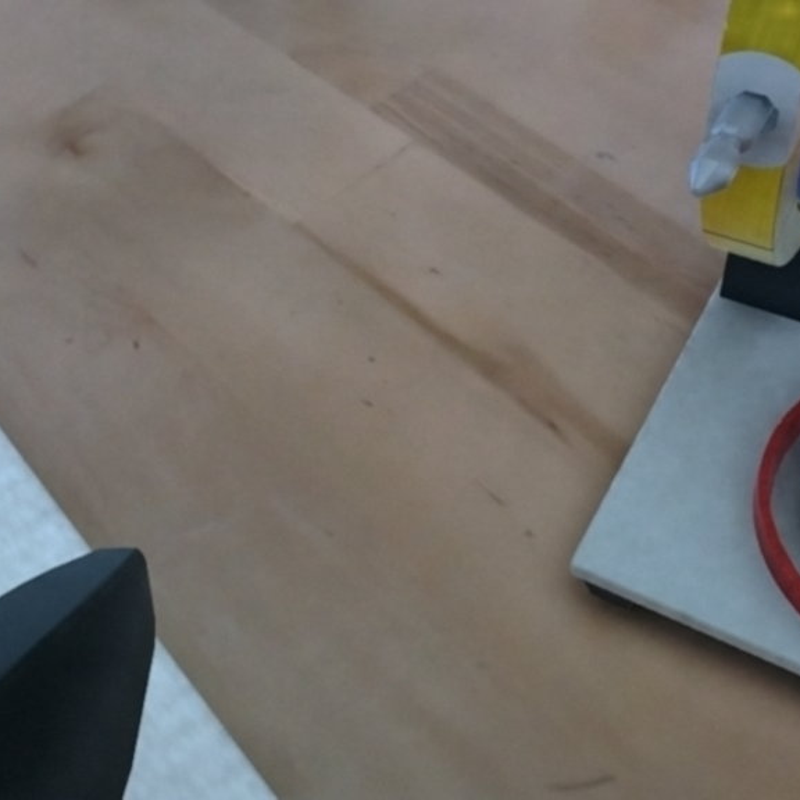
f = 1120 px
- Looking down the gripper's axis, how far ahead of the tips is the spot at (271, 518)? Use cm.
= 13.2
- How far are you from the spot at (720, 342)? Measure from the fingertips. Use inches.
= 6.1
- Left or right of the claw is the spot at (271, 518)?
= left
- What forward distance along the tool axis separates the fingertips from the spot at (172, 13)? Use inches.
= 12.0
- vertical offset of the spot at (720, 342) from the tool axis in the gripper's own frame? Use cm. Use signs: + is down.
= 2.2
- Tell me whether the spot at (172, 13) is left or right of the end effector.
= left
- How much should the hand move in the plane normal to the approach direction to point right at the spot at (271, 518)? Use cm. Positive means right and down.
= -3.6, 6.2
